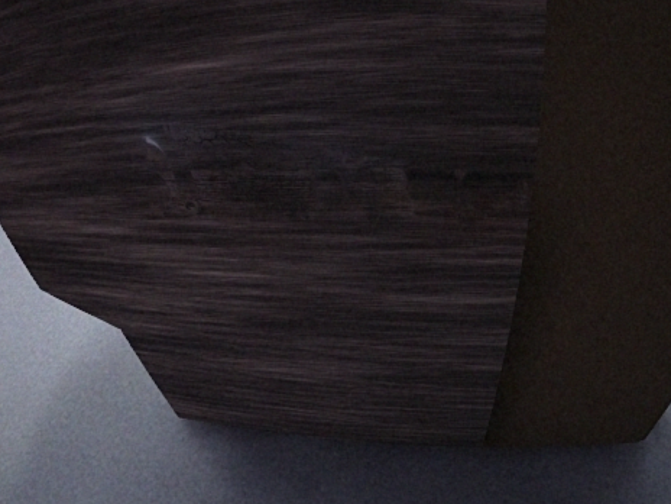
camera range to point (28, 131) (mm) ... 542
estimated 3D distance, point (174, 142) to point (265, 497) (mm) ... 657
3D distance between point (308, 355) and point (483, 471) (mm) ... 401
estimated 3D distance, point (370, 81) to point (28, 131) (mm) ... 429
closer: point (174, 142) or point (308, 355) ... point (174, 142)
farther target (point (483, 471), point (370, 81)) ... point (483, 471)
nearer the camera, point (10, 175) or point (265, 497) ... point (10, 175)
